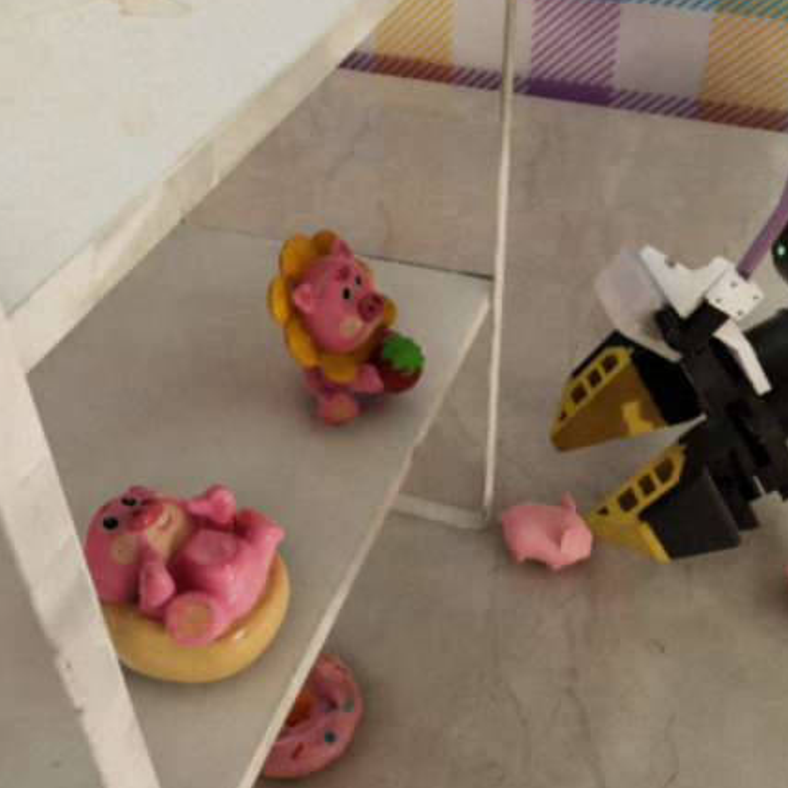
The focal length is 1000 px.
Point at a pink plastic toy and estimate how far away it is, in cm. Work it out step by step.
Pixel: (536, 532)
Opposite edges: (537, 503), (559, 566)
Size in the image = sqrt((559 - 537)^2 + (566 - 503)^2) = 67 px
Actual size: about 3.4 cm
Distance from the camera = focal length * actual size / size in the image = 1000 * 3.4 / 67 = 50.7 cm
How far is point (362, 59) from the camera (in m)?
1.116
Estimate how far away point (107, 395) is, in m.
0.388
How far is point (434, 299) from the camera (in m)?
0.438
